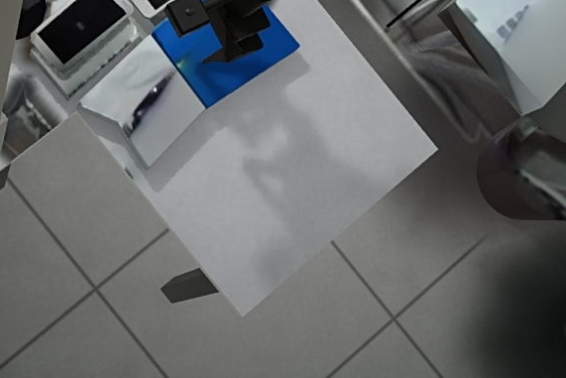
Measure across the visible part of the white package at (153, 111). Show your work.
Real size ≈ 12.5 cm
Edges: (112, 70), (179, 137)
Size in pixels = √((179 − 112)² + (137 − 70)²) = 95 px
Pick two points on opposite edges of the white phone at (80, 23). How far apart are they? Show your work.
Real size ≈ 7.1 cm
Edges: (63, 4), (99, 44)
Size in pixels = √((99 − 63)² + (44 − 4)²) = 54 px
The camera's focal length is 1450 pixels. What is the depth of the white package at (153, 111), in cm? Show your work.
Depth = focal length × real size ÷ size in pixels = 1450 × 12.5 ÷ 95 = 190.8 cm
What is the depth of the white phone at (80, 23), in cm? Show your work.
Depth = focal length × real size ÷ size in pixels = 1450 × 7.1 ÷ 54 = 190.6 cm
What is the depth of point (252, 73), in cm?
193.9
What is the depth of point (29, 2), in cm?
186.0
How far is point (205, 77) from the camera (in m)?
1.926
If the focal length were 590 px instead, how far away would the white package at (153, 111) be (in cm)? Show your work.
Depth = focal length × real size ÷ size in pixels = 590 × 12.5 ÷ 95 = 77.6 cm
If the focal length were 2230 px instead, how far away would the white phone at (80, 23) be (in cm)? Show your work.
Depth = focal length × real size ÷ size in pixels = 2230 × 7.1 ÷ 54 = 293.2 cm
